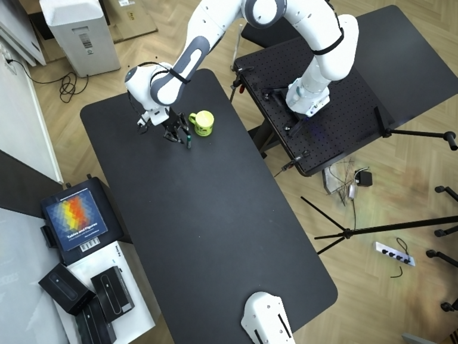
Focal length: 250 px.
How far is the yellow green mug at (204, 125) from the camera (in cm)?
120.0
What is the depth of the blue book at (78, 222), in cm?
124.0
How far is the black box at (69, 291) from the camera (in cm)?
106.5
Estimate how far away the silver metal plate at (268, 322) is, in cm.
102.8
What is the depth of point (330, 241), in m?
1.969
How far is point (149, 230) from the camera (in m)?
1.071
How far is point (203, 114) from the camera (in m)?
1.175
